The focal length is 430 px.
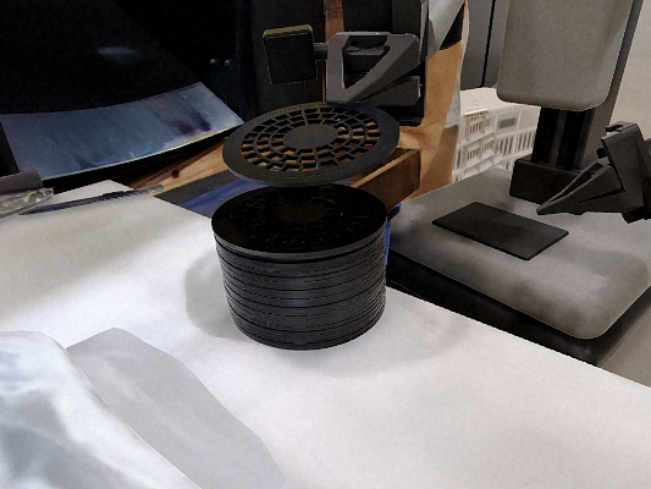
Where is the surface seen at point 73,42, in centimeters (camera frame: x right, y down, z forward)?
(-51.2, -41.1, 88.5)

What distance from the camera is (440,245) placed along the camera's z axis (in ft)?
2.646

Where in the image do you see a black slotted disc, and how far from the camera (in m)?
[232, 150], 0.240 m

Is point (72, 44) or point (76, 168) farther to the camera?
point (72, 44)

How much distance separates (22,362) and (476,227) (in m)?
0.768

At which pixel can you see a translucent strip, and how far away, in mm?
(22, 203), 421 mm

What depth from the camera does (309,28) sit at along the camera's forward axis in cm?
36.0

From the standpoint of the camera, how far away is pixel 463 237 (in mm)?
794

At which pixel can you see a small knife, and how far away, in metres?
(88, 201), 0.434 metres

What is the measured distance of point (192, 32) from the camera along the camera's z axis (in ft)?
3.206

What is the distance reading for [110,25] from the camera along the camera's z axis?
0.976 m

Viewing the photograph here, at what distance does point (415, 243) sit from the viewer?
847mm

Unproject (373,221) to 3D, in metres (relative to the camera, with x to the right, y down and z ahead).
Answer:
(0.026, -0.012, 0.234)

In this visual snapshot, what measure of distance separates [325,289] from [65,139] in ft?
2.218

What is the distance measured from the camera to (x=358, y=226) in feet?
0.752

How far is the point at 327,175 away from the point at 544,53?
0.675m

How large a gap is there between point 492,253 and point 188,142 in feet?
2.029

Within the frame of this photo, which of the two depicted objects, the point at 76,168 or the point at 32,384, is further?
the point at 76,168

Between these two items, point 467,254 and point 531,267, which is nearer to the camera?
point 531,267

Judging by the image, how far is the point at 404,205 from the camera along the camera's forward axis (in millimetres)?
930
